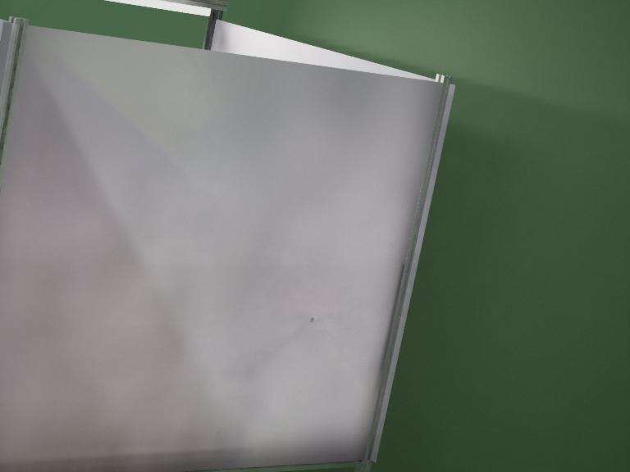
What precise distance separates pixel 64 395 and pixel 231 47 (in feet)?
5.036

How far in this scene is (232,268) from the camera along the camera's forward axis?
3910 millimetres

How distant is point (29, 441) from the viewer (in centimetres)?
367.8

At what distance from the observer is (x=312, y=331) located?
411.8 cm

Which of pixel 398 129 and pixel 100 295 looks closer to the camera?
pixel 100 295

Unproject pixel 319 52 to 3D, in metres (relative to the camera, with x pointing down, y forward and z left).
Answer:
(-0.501, 4.597, -0.012)

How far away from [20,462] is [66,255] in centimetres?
47.0

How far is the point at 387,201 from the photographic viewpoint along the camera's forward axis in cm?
416.4

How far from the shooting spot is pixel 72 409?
146.79 inches

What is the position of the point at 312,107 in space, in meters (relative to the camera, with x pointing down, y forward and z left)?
(-0.299, 3.938, 0.005)

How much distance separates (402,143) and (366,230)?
0.231 m

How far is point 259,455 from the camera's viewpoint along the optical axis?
13.492 ft

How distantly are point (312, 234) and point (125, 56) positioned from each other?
71.2 centimetres

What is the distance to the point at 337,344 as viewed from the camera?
4181mm

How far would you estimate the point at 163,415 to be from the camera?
389.3cm

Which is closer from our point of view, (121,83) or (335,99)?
(121,83)

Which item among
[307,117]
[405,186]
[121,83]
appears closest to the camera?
[121,83]

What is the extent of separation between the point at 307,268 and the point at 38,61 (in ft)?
3.020

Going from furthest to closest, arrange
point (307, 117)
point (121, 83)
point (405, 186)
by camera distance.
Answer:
1. point (405, 186)
2. point (307, 117)
3. point (121, 83)

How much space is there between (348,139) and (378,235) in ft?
0.921

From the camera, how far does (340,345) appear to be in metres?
4.189

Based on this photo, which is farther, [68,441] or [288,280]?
[288,280]

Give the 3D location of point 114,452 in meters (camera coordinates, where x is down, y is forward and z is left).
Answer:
(0.492, 3.832, 0.455)
